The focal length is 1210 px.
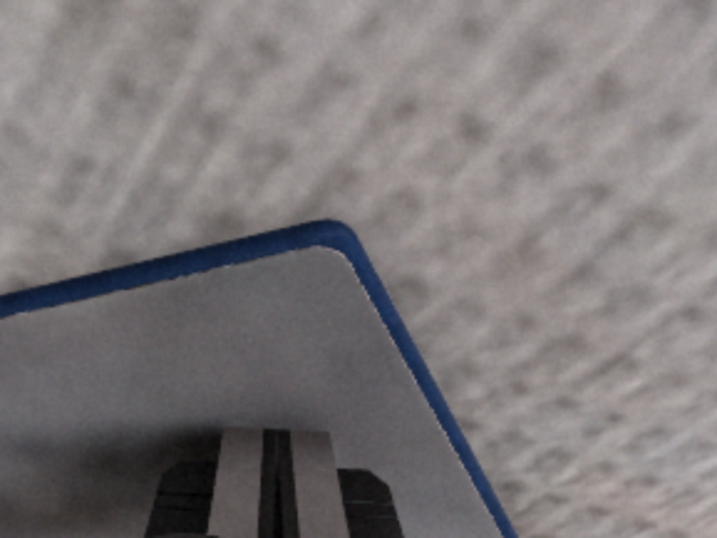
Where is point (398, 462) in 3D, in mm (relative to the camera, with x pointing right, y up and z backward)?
(5, -26, -162)

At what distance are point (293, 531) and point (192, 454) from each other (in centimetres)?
4.1

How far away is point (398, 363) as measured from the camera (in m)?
0.143

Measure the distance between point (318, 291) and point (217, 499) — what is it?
0.98 inches

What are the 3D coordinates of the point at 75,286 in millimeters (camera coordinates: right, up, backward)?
(-31, -2, -132)

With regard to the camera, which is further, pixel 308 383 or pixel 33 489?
pixel 33 489

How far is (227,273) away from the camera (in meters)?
0.129

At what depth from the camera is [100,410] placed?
5.93 inches

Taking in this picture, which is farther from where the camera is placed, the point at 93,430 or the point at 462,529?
the point at 462,529

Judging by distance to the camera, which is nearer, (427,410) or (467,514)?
(427,410)

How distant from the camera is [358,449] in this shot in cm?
15.9

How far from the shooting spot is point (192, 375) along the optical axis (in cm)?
14.5

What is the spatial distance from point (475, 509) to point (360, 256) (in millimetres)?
59

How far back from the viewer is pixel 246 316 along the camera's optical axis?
0.135 m

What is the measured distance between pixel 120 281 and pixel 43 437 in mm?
36

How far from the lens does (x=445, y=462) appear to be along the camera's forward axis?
16.2 cm

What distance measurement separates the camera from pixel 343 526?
0.406 ft

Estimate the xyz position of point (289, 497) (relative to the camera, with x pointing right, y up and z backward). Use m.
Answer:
(-0.008, -0.025, -0.130)

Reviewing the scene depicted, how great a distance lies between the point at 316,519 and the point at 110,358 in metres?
0.034

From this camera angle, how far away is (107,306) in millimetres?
133
